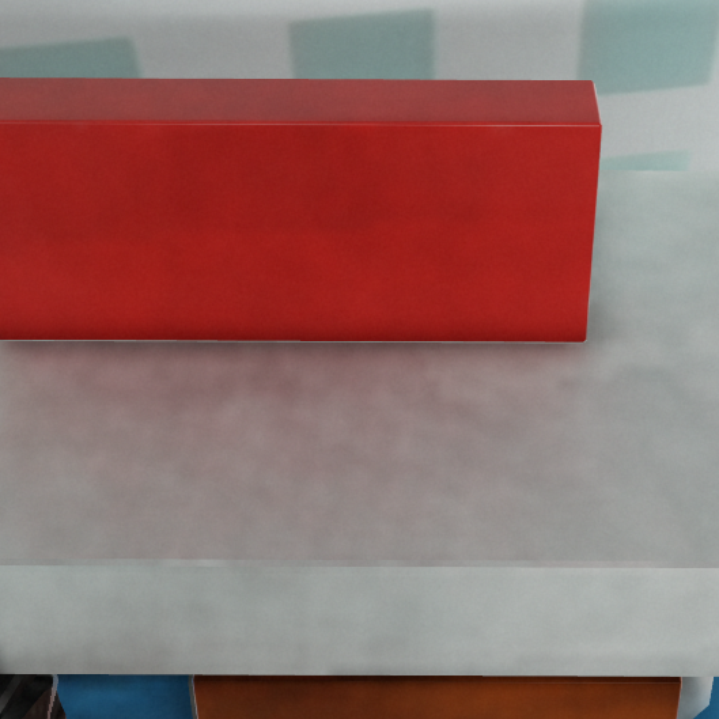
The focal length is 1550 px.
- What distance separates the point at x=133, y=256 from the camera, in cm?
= 11.2
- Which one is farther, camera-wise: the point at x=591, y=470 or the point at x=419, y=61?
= point at x=419, y=61
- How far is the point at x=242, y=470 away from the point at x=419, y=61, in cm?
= 23.2
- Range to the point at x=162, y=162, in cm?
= 10.8
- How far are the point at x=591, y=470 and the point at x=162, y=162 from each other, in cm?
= 3.6
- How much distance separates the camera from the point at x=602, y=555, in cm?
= 9.6
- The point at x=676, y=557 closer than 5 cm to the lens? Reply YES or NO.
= NO.
